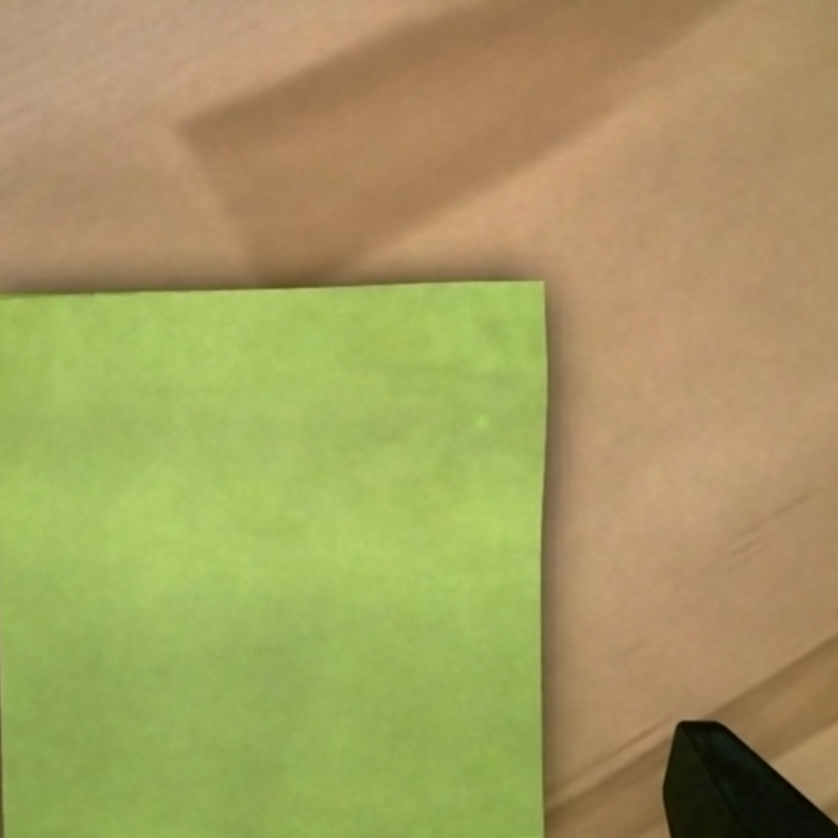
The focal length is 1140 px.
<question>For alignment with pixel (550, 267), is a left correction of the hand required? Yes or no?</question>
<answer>No.</answer>
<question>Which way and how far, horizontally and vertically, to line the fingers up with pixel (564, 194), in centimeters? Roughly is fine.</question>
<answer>Slide 4 centimetres to the right and 3 centimetres up.</answer>
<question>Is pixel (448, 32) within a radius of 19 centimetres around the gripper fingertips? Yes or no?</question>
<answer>Yes.</answer>
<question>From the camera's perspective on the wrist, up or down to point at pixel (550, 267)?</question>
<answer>It has to go up to point at pixel (550, 267).</answer>
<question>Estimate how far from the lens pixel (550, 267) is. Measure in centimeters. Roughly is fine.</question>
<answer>17 centimetres or so.</answer>
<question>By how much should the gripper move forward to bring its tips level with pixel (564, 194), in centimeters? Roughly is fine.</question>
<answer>Approx. 8 centimetres.</answer>
